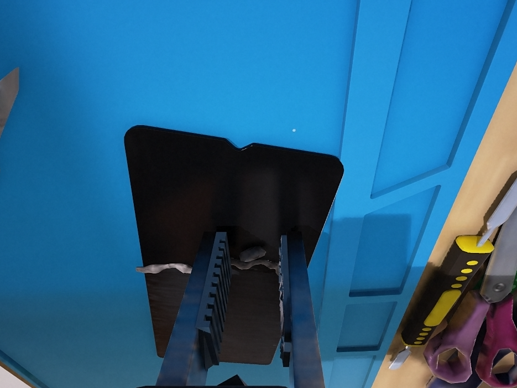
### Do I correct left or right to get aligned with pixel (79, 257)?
left

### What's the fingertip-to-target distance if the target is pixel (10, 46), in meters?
0.100 meters

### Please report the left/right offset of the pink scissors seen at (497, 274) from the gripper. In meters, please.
right by 0.115 meters

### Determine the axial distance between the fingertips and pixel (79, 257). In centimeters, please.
1.0 centimeters

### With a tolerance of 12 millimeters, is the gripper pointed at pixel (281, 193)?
no

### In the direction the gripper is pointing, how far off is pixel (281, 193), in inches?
0.3 inches

